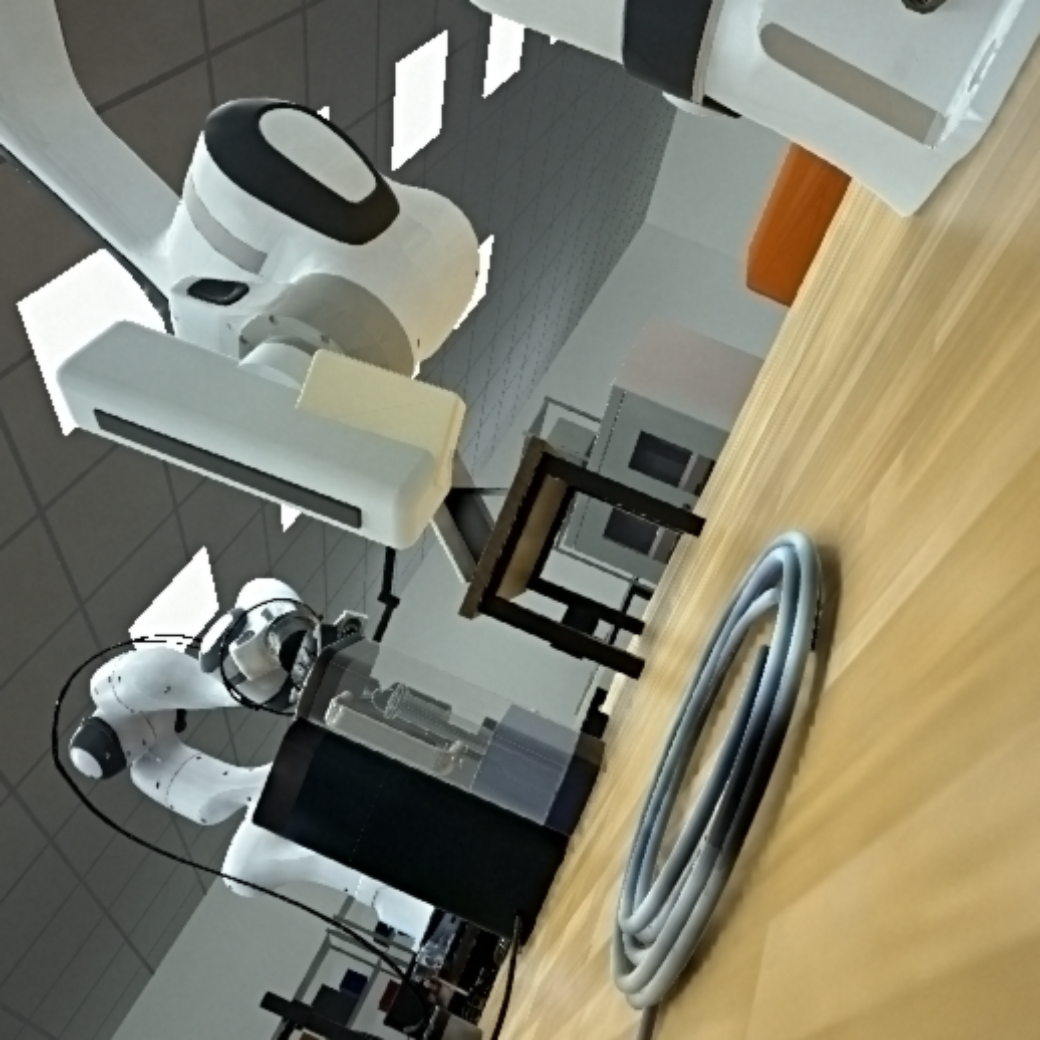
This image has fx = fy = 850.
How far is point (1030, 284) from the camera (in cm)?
17.6
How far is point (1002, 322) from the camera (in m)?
0.184
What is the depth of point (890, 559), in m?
0.193
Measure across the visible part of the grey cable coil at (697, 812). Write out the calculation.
Actual size: about 14.0 cm
Edge pixels: (627, 1001), (803, 532)
Apparent size = sqrt((803 - 627)^2 + (1001 - 532)^2) = 501 px
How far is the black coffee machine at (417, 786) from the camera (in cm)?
85.6
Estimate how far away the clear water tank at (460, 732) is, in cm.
85.3
